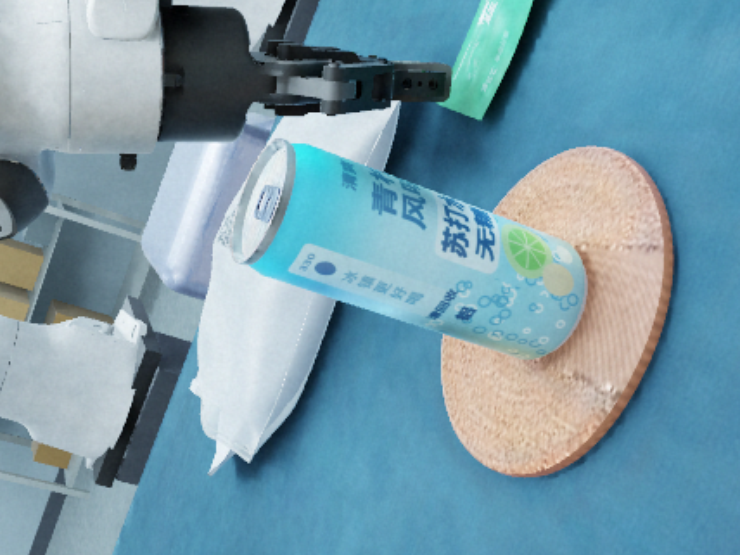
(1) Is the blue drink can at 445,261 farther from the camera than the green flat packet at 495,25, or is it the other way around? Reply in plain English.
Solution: I'd go with the green flat packet.
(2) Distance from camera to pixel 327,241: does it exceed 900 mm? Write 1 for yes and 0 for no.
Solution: 0
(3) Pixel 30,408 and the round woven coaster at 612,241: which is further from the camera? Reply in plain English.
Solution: My answer is pixel 30,408.
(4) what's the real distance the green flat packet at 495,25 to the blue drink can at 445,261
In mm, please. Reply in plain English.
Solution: It comes to 232 mm.
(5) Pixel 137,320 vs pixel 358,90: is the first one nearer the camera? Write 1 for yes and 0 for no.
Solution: 0
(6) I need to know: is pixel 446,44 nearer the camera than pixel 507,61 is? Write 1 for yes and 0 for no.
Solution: 0
